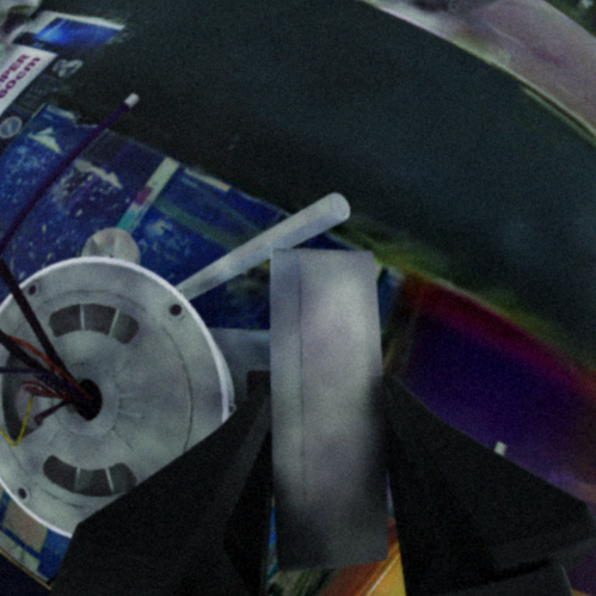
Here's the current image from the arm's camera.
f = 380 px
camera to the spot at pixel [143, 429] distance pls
Approx. 13.2 centimetres.
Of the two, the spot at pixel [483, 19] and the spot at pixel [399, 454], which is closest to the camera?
The spot at pixel [399, 454].
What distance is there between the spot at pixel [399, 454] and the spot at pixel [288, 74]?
Approx. 37.8 centimetres.
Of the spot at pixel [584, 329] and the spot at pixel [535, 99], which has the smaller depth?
The spot at pixel [584, 329].
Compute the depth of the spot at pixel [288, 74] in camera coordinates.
Approx. 34.9 centimetres.
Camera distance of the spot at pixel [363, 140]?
Approx. 33.6 centimetres.
